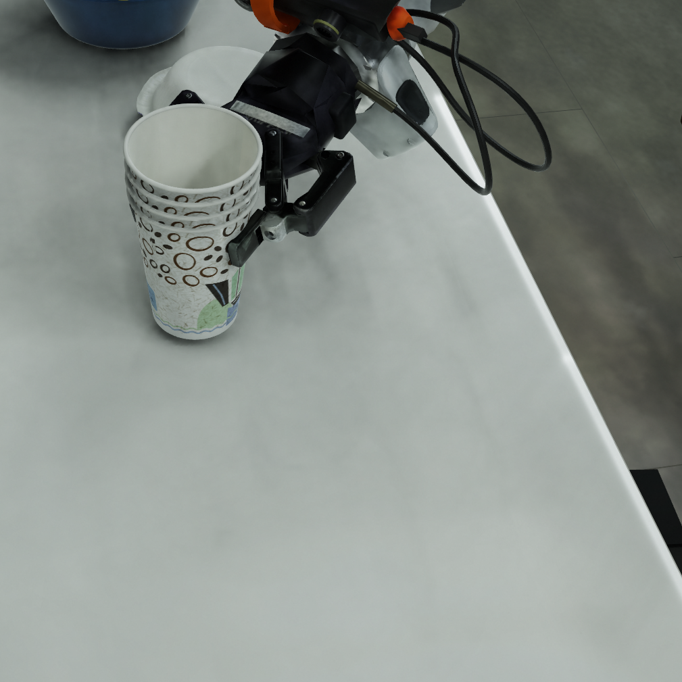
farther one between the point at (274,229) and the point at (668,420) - The point at (668,420).
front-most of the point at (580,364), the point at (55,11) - The point at (55,11).
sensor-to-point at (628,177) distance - 2.68 meters.
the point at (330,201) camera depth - 0.97 meters.
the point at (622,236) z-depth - 2.55 meters.
